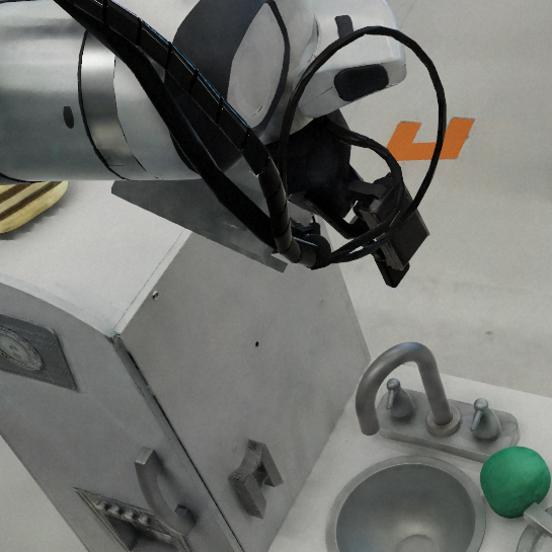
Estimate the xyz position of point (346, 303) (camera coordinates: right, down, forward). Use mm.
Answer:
(78, 30, 1256)

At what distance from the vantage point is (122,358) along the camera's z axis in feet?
3.059

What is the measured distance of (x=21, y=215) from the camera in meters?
1.028

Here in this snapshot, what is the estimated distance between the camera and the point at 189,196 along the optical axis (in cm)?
67.7

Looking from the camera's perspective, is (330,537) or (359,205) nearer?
(359,205)

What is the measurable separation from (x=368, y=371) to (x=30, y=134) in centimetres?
59.9

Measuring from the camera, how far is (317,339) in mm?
1211

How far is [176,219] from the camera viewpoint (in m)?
0.679

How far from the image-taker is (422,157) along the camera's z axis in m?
2.245

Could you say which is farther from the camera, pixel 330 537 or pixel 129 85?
pixel 330 537

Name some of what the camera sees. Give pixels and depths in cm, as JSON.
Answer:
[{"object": "grey tap", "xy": [400, 356], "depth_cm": 111.2}, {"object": "green ball", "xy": [500, 480], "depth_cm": 111.0}, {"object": "toy sink bowl", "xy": [395, 550], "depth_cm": 122.1}, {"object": "tap handle", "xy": [492, 429], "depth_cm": 117.9}]

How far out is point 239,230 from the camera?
65.0 centimetres

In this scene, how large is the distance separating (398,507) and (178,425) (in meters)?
0.333

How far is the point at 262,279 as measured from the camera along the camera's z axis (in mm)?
1093

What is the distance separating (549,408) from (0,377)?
0.566 metres

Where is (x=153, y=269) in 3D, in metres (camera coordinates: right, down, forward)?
(-0.102, -0.005, 0.962)

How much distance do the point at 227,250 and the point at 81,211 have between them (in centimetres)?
13.8
